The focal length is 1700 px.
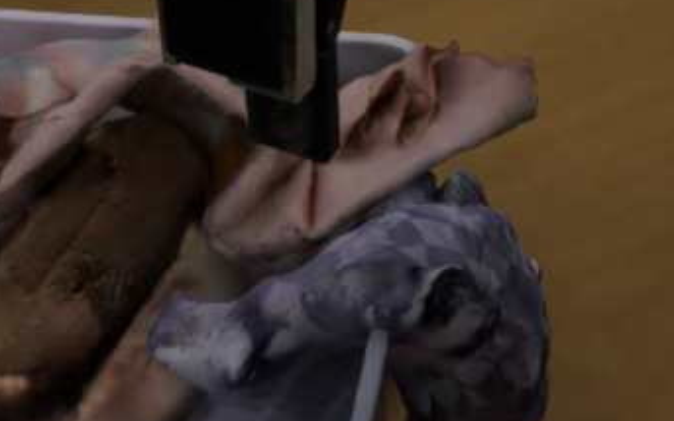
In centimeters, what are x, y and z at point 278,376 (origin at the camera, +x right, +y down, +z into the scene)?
(-2.0, 5.7, 58.7)

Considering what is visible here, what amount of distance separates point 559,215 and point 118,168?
28.2 centimetres

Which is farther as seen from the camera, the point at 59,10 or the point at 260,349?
the point at 59,10

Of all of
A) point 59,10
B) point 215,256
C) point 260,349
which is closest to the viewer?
point 260,349

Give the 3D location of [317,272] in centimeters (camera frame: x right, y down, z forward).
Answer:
(-0.6, 2.0, 55.5)

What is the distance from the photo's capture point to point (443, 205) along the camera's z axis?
57.8 cm

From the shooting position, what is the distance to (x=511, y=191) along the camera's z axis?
0.824m

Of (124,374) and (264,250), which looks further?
(124,374)

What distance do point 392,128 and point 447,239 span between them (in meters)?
0.058

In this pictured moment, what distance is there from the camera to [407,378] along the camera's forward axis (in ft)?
1.910

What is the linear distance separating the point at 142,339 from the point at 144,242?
4.8 cm

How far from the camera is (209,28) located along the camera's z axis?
35.5 cm

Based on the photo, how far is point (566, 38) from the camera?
91.0cm

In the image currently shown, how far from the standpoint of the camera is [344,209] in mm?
578

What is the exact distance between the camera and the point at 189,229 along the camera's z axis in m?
0.606

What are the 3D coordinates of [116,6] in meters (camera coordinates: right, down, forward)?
(-0.124, -0.114, 0.954)

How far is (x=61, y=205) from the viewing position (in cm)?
60.0

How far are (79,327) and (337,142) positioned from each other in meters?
0.236

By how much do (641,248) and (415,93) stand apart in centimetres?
21.8

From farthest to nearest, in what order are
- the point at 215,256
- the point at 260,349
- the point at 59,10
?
1. the point at 59,10
2. the point at 215,256
3. the point at 260,349

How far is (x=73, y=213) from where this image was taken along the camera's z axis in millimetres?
600

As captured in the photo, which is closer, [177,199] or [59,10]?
[177,199]

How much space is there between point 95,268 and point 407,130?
122 millimetres
